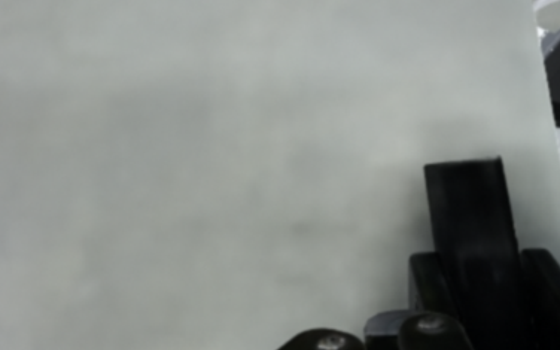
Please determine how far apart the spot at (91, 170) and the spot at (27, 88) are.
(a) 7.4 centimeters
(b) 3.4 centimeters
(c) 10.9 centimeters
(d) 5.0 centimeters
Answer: d
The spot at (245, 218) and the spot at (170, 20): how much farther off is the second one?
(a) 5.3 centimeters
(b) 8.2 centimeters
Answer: a
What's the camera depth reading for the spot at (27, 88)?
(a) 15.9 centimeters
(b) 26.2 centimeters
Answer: b
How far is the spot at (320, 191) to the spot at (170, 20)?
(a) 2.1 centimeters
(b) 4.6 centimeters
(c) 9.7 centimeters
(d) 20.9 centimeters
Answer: c
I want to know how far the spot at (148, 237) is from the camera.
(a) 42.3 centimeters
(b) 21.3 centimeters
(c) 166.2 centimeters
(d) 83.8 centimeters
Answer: b
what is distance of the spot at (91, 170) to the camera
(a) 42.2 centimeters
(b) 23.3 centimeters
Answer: b
